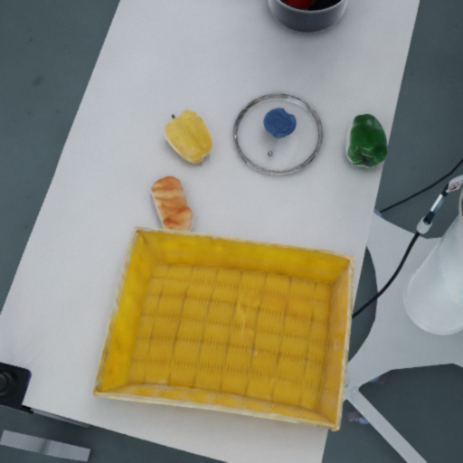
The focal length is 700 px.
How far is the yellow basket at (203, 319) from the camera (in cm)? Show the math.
True size: about 39.4 cm
Edge pixels: (111, 308), (348, 343)
Size in the image = sqrt((348 - 111)^2 + (343 - 308)^2) = 240 px
Distance = focal length * true size / size in the image = 700 * 39.4 / 240 = 114.9 cm
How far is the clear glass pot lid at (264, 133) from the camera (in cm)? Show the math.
True size: about 17.0 cm
Edge pixels: (233, 133), (322, 133)
Size in the image = 322 - 233 = 89 px
Distance = focal length * true size / size in the image = 700 * 17.0 / 89 = 133.7 cm
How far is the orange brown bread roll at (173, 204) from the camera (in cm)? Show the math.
True size: about 5.7 cm
Edge pixels: (157, 211), (187, 200)
Size in the image = sqrt((187 - 157)^2 + (211 - 200)^2) = 32 px
Distance = focal length * true size / size in the image = 700 * 5.7 / 32 = 124.7 cm
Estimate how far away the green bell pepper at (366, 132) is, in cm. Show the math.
True size: about 10.1 cm
Edge pixels: (366, 113), (366, 167)
Size in the image = 167 - 113 = 54 px
Distance = focal length * true size / size in the image = 700 * 10.1 / 54 = 130.9 cm
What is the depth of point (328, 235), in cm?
127.3
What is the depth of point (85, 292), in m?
1.250
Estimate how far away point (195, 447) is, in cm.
115.5
